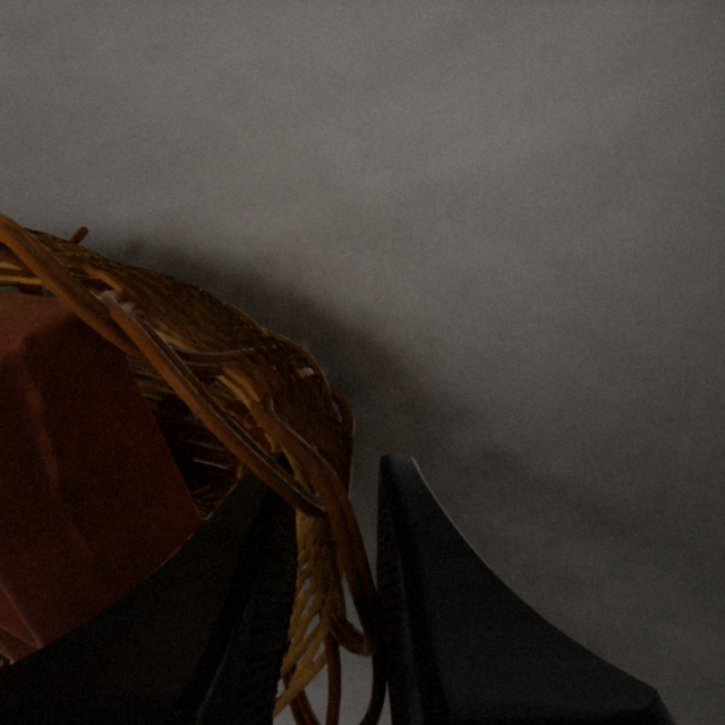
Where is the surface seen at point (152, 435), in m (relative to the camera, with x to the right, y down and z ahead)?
(-0.038, 0.013, 0.138)

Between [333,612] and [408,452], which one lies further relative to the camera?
[408,452]

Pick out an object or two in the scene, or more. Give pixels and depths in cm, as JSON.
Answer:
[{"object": "yellow wicker basket", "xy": [212, 324], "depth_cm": 12.5}]

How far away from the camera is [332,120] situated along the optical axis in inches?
5.63

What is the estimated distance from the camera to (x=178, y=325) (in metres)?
0.12

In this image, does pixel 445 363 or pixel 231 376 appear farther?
pixel 445 363

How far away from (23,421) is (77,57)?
8.6 cm

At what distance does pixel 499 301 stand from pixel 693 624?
0.267ft

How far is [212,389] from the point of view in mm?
157

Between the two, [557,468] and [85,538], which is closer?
[85,538]

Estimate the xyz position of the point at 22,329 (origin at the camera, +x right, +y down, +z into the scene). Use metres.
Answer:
(-0.050, -0.005, 0.113)

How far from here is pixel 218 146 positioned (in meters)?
0.15

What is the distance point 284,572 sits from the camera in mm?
119

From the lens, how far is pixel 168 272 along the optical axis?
0.17 m

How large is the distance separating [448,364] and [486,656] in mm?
87

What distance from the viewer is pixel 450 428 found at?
16.3 cm

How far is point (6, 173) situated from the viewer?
181mm
